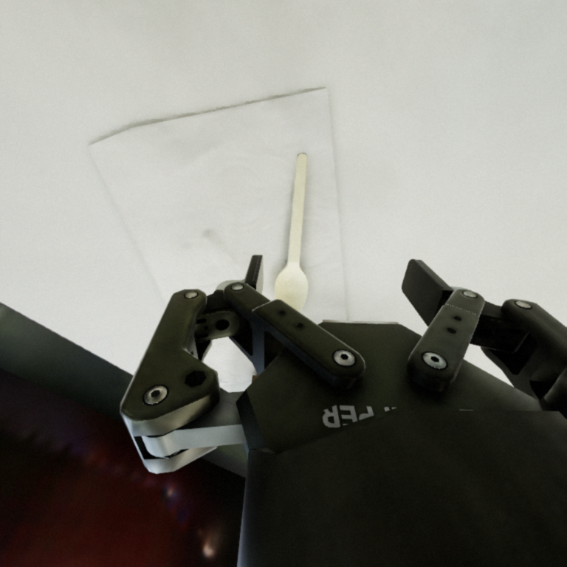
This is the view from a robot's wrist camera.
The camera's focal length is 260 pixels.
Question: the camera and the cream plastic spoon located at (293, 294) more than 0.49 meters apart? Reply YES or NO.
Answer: NO.

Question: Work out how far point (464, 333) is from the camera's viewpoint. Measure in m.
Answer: Approximately 0.084 meters.

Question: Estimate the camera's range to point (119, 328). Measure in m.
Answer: It's about 0.278 meters away.

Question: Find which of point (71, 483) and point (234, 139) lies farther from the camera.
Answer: Point (71, 483) is more distant.

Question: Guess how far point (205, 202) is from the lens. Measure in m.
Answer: It's about 0.214 meters away.

